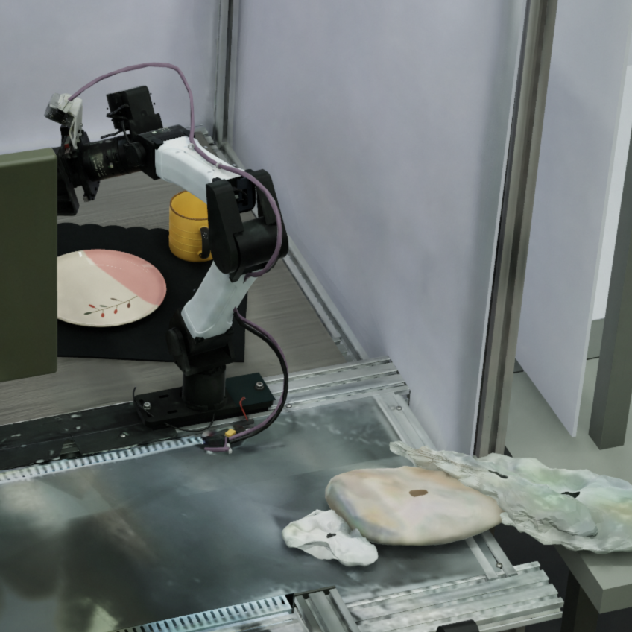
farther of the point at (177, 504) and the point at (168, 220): point at (168, 220)
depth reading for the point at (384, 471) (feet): 12.7
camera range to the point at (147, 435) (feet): 13.0
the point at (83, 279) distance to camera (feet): 14.1
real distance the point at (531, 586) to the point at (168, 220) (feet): 3.3
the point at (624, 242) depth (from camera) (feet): 12.5
